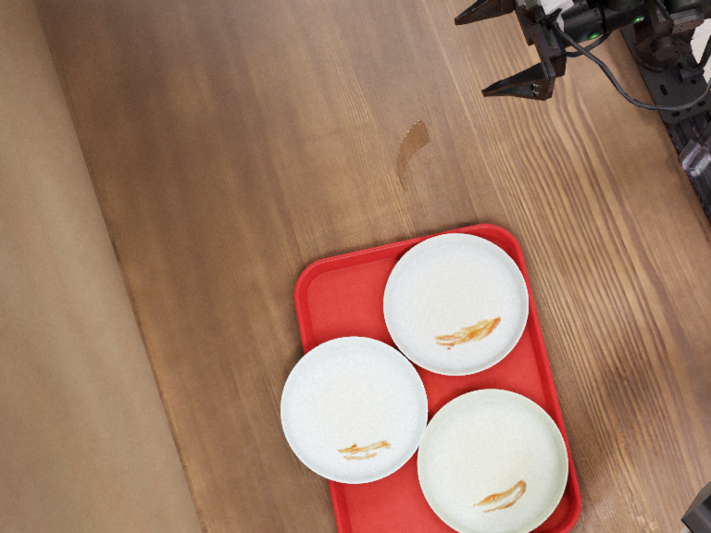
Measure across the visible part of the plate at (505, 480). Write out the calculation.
Physical size ≈ 18.5 cm
Edges: (417, 460), (568, 460)
Size in the image = 568 - 417 = 151 px
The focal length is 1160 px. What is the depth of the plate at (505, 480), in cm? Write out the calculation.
Depth = focal length · physical size / size in the image = 1160 · 18.5 / 151 = 142.1 cm
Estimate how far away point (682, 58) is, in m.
1.423
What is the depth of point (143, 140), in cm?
159.6
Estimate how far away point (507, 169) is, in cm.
152.7
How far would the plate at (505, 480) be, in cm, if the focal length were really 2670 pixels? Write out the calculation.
Depth = focal length · physical size / size in the image = 2670 · 18.5 / 151 = 327.1 cm
